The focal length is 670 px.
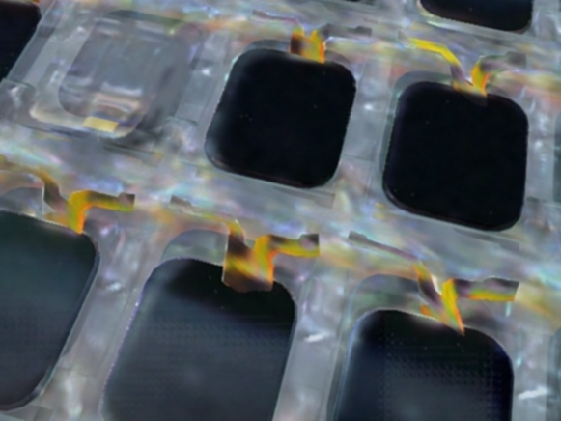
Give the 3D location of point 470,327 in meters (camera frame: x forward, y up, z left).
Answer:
(0.155, -0.026, -0.043)

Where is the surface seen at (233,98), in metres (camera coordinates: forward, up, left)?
(0.186, 0.031, 0.013)

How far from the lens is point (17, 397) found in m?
0.142

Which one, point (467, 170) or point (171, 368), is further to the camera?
point (467, 170)

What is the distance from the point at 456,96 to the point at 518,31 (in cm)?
3.5

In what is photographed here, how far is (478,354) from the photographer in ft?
0.496

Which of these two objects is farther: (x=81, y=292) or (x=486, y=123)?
(x=486, y=123)

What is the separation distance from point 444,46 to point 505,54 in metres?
0.018

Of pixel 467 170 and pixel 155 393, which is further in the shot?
pixel 467 170

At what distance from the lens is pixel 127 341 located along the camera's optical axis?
14.9cm

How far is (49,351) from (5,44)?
97 mm

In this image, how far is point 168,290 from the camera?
156 millimetres

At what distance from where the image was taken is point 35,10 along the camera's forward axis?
201 millimetres

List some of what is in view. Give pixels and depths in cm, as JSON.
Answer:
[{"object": "watch screen", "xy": [3, 275], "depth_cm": 15.6}]

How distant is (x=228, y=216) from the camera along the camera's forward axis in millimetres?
165

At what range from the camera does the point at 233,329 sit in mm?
152

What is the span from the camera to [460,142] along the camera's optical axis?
0.596 feet
